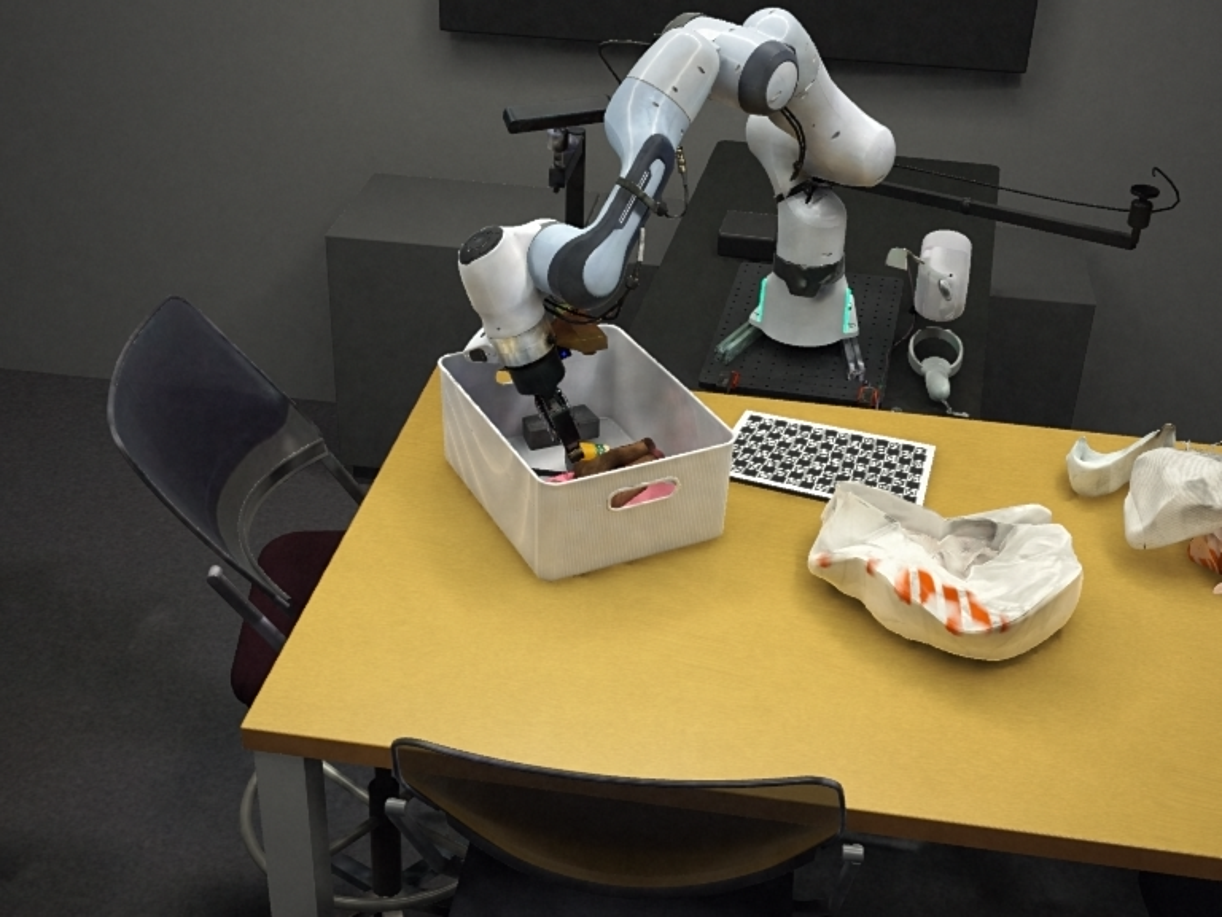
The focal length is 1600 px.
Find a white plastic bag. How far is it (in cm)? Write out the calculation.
Location: (931, 564)
Endpoints: (808, 556), (1080, 591)
Apparent size = √((1080 - 808)² + (591 - 556)²) = 274 px
Actual size ≈ 33.6 cm
Distance = focal length × actual size / apparent size = 1600 × 33.6 / 274 = 196.2 cm
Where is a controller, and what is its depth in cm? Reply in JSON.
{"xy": [937, 368], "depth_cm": 265.0}
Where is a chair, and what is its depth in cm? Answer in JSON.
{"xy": [196, 435], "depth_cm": 234.8}
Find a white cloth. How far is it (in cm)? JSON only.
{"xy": [1192, 507], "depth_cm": 209.5}
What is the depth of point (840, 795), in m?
1.606
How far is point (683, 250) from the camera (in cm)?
309.5
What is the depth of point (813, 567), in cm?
205.7
